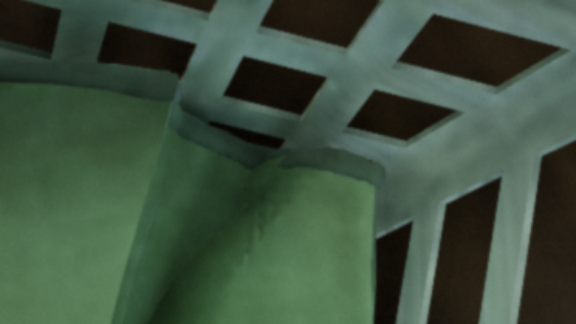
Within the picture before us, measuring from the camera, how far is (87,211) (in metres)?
0.135

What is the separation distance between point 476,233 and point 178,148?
5.3cm

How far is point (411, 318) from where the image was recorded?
0.167 m

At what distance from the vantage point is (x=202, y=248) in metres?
0.168

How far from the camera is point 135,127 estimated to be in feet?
0.447

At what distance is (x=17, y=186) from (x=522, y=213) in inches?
2.34

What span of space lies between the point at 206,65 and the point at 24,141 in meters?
0.030

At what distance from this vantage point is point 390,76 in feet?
0.498

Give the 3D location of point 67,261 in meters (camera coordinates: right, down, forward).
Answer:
(-0.024, 0.011, 0.135)

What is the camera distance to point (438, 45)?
194 millimetres

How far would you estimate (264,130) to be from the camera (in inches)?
6.67

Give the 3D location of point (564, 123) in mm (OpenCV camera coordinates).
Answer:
(32, -5, 148)

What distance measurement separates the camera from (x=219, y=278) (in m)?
0.166

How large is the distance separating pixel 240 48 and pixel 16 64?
2.8 cm

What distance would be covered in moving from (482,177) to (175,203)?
0.129 feet

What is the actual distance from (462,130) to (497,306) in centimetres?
2.3

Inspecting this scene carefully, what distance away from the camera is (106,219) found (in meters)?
0.135

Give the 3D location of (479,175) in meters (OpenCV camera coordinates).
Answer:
(0.024, 0.002, 0.161)
